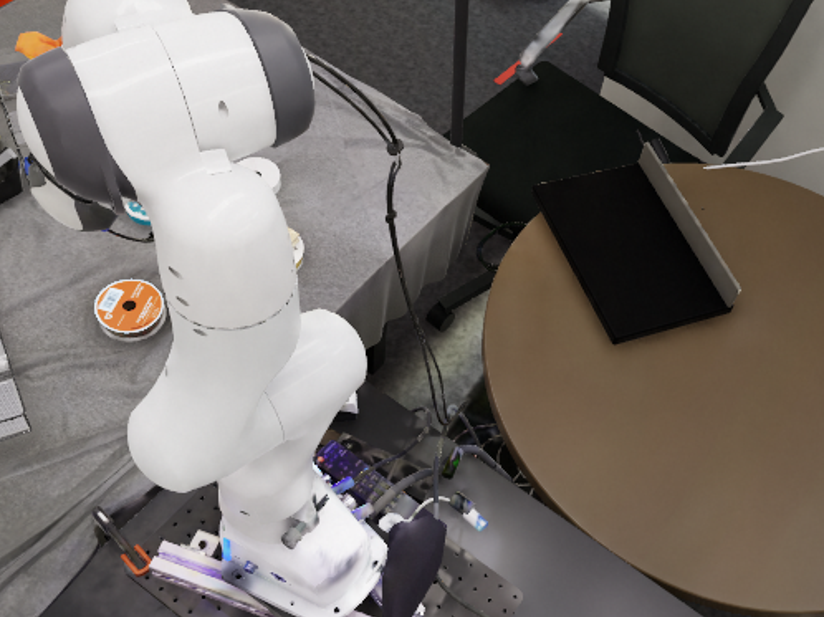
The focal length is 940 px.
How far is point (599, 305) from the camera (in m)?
1.606
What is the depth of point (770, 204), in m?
1.824
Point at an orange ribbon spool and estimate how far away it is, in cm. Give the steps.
Pixel: (128, 318)
Edges: (99, 320), (162, 299)
Apparent size = sqrt((162 - 99)^2 + (320 - 299)^2) = 66 px
Actual size: about 9.7 cm
Distance from the camera = focal length * actual size / apparent size = 940 * 9.7 / 66 = 138.2 cm
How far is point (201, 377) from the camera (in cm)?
83.4
